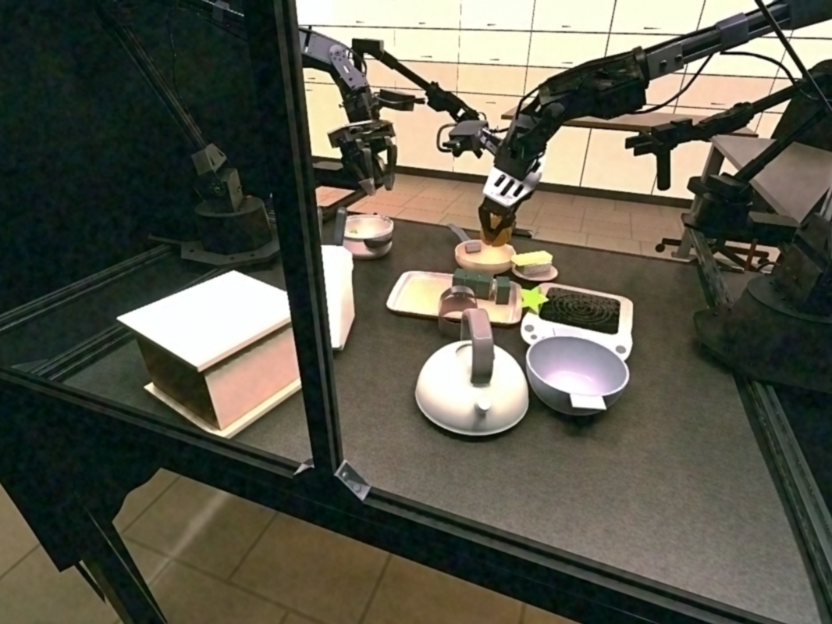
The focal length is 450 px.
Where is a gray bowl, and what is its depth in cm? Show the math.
Position in the image: (571, 388)
Endpoints: (530, 346), (615, 399)
Size in pixels = √((615 - 530)² + (399 - 346)²) = 100 px
True size ≈ 12.1 cm
Distance = focal length × true size / size in pixels = 450 × 12.1 / 100 = 54.5 cm
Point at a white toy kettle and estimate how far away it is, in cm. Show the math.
Position in the image: (459, 372)
Endpoints: (420, 408), (509, 355)
Size in pixels = √((509 - 420)² + (408 - 355)²) = 104 px
True size ≈ 12.2 cm
Distance = focal length × true size / size in pixels = 450 × 12.2 / 104 = 52.8 cm
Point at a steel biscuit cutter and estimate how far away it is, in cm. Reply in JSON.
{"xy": [467, 303], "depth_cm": 69.5}
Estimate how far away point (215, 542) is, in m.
1.183
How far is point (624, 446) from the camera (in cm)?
50.5
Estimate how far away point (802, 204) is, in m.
1.452
